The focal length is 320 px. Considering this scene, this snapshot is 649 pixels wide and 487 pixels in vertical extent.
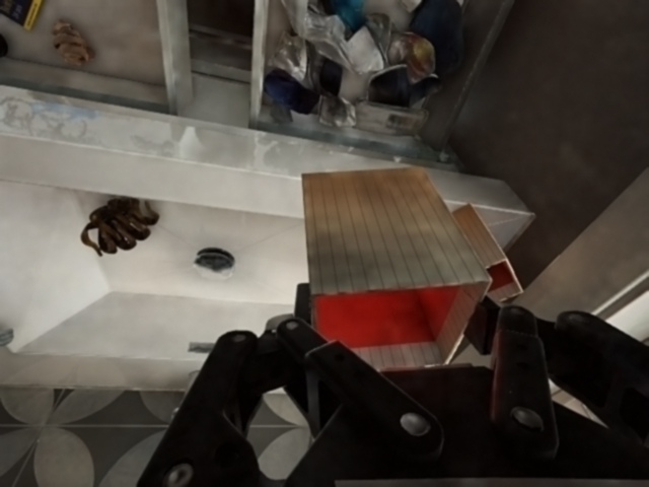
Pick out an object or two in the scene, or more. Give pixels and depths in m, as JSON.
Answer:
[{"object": "silvery grey packet", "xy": [331, 113], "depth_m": 0.482}, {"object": "tan hair clip", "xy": [78, 52], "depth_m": 0.405}, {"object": "crumpled silvery wrapper", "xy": [286, 51], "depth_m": 0.419}]

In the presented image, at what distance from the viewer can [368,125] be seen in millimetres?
495

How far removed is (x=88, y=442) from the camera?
0.520 meters

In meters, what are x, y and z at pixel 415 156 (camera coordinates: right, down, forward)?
(0.146, -0.140, 0.510)

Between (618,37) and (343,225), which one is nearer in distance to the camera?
(343,225)

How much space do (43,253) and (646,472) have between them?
599 mm

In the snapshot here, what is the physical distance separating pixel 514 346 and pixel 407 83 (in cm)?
47.4

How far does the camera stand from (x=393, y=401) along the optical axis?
7.4 cm

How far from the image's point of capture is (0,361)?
19.65 inches

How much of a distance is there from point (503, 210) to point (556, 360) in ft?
0.902

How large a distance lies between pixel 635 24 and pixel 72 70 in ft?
2.158

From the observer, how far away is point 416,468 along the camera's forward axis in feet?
0.212

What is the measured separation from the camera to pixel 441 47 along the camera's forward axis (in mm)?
434

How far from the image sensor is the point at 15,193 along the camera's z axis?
1.253 ft

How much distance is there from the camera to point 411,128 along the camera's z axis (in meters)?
0.504

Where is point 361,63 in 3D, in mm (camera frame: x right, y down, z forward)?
(49, -238, 419)

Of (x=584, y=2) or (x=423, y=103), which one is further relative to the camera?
(x=423, y=103)

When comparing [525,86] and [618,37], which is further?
[525,86]
